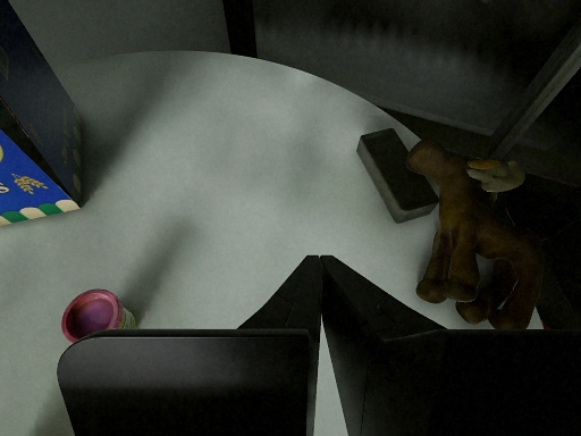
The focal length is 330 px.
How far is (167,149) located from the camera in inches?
18.38

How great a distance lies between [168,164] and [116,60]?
0.251m

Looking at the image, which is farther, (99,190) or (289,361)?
(99,190)

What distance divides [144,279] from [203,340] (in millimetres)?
375

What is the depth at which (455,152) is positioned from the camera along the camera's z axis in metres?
1.851

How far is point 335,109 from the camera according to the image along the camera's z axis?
508mm

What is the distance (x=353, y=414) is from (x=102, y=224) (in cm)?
41.5

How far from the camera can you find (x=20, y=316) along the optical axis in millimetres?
353

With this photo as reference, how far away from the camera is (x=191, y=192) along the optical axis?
17.01 inches

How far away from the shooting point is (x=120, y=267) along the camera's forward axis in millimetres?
381

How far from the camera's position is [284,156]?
1.519ft

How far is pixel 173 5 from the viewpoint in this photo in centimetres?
123.5

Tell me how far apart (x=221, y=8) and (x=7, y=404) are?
1666 mm

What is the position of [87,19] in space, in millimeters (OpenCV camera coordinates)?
(-571, -559, 943)

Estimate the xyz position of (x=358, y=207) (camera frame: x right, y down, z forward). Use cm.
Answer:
(8.6, -1.4, 42.4)

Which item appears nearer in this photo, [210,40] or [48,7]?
[48,7]

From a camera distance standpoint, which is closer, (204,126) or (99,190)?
(99,190)
